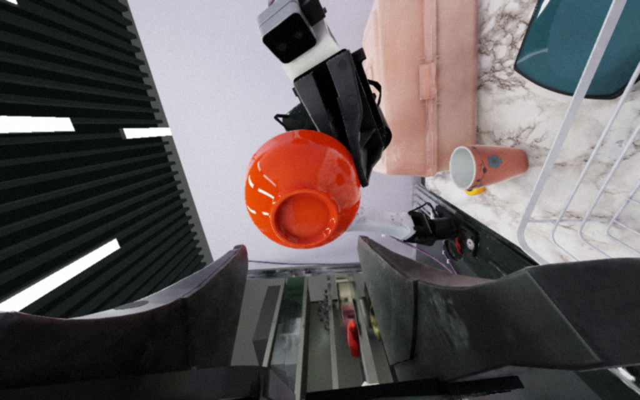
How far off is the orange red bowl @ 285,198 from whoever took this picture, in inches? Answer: 6.4
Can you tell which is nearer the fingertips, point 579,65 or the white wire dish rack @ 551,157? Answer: white wire dish rack
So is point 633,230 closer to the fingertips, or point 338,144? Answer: point 338,144
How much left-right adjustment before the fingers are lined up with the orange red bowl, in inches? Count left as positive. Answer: 0.3
